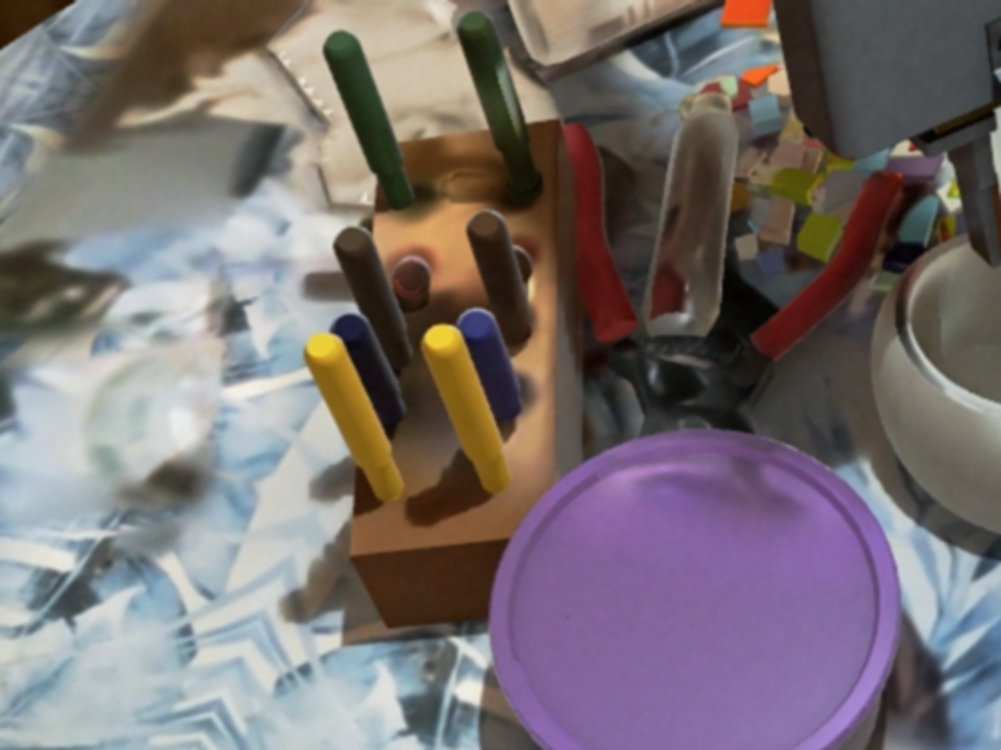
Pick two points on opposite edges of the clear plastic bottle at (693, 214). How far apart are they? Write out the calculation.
Real size ≈ 2.9 cm
Opposite edges: (662, 211), (727, 218)
Size in pixels = √((727 - 662)² + (218 - 211)²) = 65 px
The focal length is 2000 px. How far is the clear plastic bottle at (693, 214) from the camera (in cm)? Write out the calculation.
Distance from the camera = focal length · real size / size in pixels = 2000 · 2.9 / 65 = 89.2 cm
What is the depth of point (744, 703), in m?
0.709
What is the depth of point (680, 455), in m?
0.765
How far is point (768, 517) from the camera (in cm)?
74.4
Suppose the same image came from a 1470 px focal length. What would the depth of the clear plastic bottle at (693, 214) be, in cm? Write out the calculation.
Distance from the camera = focal length · real size / size in pixels = 1470 · 2.9 / 65 = 65.6 cm
